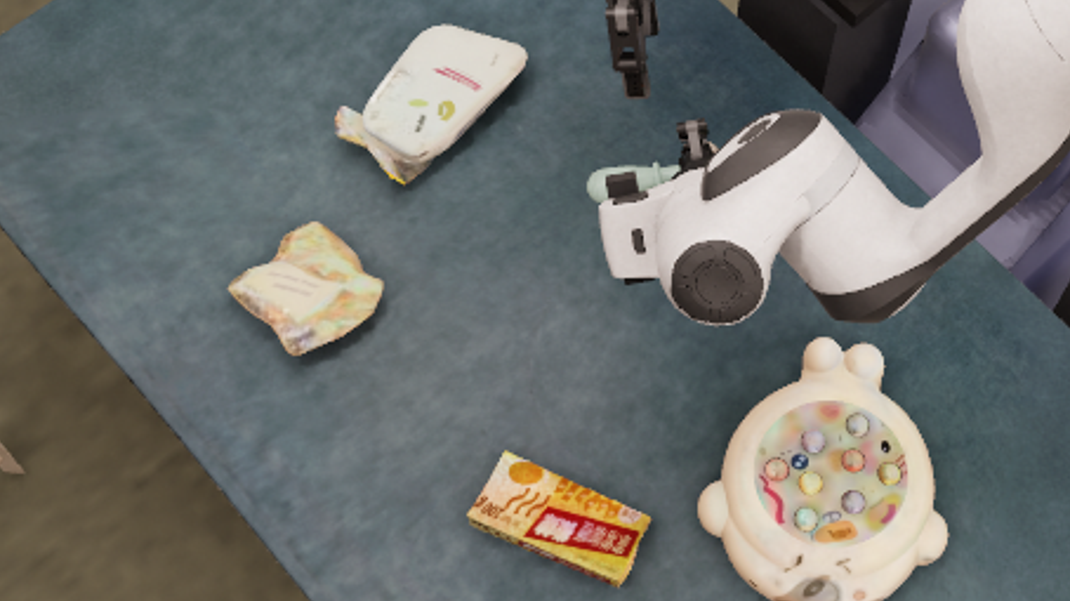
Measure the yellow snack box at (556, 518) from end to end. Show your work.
True size ≈ 15.2 cm
Edges: (485, 487), (636, 554)
Size in pixels = sqrt((636 - 485)^2 + (554 - 487)^2) = 165 px
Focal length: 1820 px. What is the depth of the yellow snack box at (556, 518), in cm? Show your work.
Distance from the camera = focal length * true size / size in pixels = 1820 * 15.2 / 165 = 167.7 cm
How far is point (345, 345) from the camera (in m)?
1.76
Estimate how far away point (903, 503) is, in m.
1.68
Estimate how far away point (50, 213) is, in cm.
179.5
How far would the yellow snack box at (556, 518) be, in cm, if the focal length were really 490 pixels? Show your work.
Distance from the camera = focal length * true size / size in pixels = 490 * 15.2 / 165 = 45.1 cm
